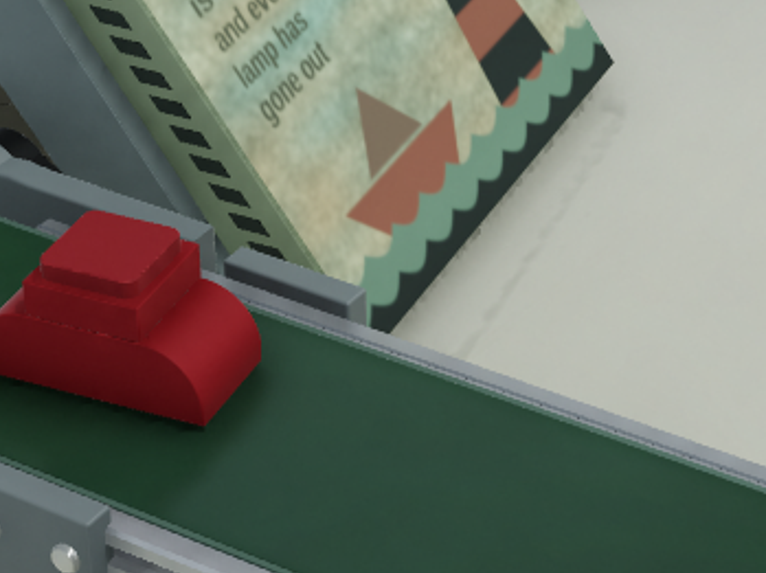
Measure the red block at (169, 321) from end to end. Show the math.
Real size ≈ 5.9 cm
Edge pixels: (22, 285), (261, 345)
Apparent size = √((261 - 22)² + (345 - 285)²) = 246 px
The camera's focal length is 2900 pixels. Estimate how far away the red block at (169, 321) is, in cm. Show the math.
Depth = focal length · real size / apparent size = 2900 · 5.9 / 246 = 69.6 cm
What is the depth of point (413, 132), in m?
0.85
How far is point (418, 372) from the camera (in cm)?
69.8
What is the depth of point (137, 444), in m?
0.67
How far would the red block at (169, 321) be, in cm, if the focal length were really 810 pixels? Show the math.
Depth = focal length · real size / apparent size = 810 · 5.9 / 246 = 19.4 cm
